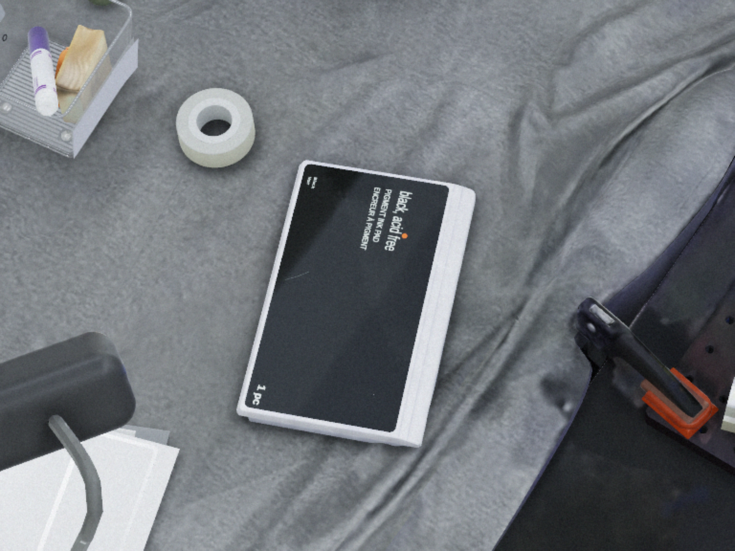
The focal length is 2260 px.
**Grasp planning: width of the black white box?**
0.12 meters

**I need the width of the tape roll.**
0.05 meters

